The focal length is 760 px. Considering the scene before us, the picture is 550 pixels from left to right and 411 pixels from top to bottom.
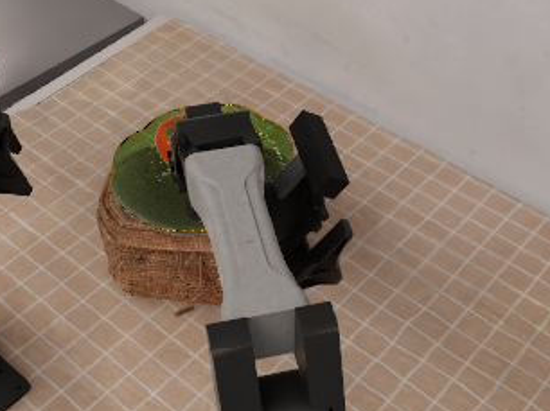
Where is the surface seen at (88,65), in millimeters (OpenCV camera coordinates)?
(-359, -267, 1489)

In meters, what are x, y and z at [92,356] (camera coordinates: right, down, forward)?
(-0.250, 0.207, 1.022)

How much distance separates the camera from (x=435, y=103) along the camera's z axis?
4.125 feet

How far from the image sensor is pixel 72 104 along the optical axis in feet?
4.60

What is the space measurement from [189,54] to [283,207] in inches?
32.26

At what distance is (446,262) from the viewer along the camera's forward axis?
113.3 centimetres

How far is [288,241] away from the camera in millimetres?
782

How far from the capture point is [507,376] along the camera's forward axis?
39.19 inches

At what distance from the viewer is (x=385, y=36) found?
125.3cm

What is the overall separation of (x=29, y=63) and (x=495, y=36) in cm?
90.1

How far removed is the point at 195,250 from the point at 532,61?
21.43 inches

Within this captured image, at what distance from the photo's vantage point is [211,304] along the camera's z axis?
1.08m

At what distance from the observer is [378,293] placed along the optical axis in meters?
1.10

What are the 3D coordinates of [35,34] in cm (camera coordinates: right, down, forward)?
(-49.5, -34.8, 159.6)

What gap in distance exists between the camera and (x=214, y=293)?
105.6cm
